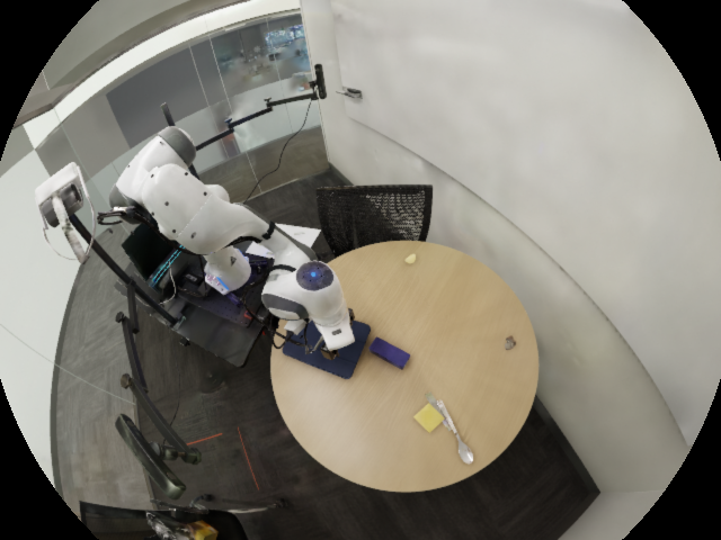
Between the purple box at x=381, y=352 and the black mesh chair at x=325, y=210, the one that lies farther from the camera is the black mesh chair.
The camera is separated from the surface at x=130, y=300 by 60.8cm.
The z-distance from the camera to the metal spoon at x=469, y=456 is 55.4cm.
